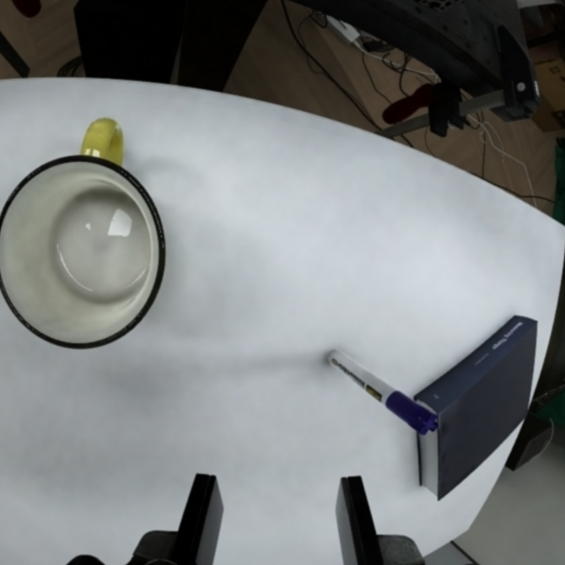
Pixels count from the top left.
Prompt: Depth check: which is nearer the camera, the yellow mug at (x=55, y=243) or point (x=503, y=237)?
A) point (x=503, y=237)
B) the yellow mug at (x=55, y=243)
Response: B) the yellow mug at (x=55, y=243)

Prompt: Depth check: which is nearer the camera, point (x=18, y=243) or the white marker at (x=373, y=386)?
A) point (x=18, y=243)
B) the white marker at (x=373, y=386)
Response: A) point (x=18, y=243)

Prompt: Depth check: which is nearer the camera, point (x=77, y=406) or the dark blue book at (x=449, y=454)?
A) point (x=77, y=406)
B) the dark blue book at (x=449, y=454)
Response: A) point (x=77, y=406)

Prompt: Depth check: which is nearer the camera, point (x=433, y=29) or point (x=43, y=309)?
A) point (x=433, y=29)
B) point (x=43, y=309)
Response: B) point (x=43, y=309)

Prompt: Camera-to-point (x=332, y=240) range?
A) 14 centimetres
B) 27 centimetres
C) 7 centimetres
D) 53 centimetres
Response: B) 27 centimetres

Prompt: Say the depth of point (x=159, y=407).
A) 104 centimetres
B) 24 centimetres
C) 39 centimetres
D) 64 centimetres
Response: B) 24 centimetres

